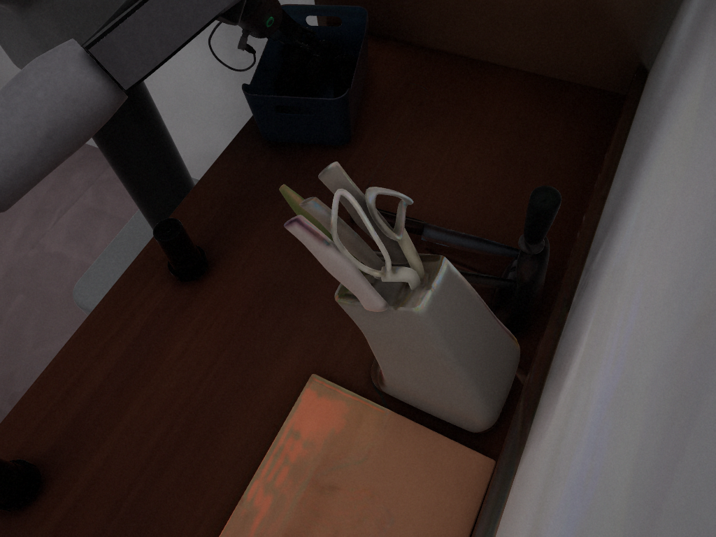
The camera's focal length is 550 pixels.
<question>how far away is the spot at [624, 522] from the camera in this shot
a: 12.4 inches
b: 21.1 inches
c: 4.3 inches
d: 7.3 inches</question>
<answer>d</answer>
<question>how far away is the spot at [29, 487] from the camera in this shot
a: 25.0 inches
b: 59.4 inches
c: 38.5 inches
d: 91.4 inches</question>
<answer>a</answer>
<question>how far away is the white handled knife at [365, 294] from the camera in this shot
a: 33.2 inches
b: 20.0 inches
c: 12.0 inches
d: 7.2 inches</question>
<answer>b</answer>
